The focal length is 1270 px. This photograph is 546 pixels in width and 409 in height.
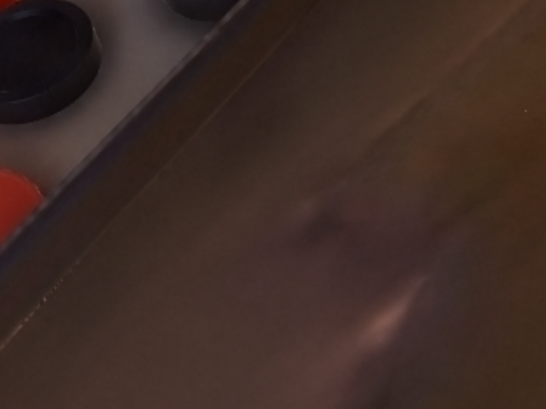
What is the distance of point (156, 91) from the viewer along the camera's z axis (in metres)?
0.194

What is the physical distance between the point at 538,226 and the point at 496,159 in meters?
0.035

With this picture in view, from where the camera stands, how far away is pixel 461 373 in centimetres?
42.4

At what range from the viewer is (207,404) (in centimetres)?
43.6

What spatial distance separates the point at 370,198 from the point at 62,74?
0.765 feet

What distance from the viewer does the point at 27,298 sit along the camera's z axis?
0.219 m

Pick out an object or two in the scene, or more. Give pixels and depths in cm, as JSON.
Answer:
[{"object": "black disc", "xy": [18, 44], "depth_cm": 27.4}]

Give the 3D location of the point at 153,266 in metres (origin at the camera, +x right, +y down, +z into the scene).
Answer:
(-0.046, 0.024, 0.480)

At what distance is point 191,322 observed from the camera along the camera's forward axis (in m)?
0.460

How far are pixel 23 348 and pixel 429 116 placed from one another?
180mm

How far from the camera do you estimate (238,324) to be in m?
0.455

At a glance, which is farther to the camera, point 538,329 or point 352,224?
point 352,224

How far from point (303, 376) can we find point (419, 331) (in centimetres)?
4.2

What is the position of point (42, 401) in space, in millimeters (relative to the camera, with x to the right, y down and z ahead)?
(-83, 71, 451)

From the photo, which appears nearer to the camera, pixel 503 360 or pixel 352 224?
pixel 503 360

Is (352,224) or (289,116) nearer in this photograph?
(352,224)

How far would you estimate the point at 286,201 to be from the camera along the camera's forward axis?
1.598 ft

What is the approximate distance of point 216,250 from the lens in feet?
1.571
